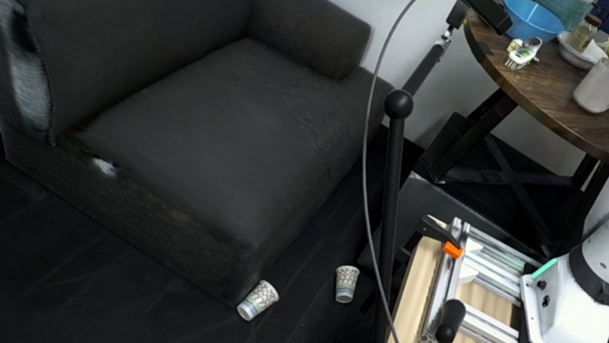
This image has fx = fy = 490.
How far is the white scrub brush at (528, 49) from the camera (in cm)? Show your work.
Real span ≈ 10.1 cm
Edge pixels: (508, 66), (541, 40)
Apparent span = √((541 − 508)² + (66 − 40)²) = 42 px
Depth = focal length × real span ÷ apparent span = 490 × 10.1 ÷ 42 = 117.8 cm
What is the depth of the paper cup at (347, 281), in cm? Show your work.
Real span ≈ 13.2 cm
Edge pixels: (347, 265), (347, 302)
Apparent span = 302 − 265 = 37 px
Depth = focal length × real span ÷ apparent span = 490 × 13.2 ÷ 37 = 174.8 cm
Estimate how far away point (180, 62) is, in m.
1.717
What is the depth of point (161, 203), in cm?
141.4
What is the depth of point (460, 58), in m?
2.079
